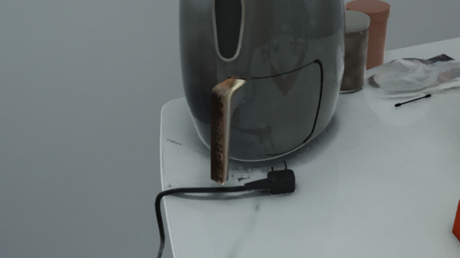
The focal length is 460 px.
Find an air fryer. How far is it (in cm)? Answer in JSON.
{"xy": [263, 17], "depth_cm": 51.7}
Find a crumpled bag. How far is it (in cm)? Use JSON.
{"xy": [407, 76], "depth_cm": 75.5}
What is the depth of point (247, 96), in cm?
54.1
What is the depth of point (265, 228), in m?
0.530
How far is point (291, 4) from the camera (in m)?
0.525
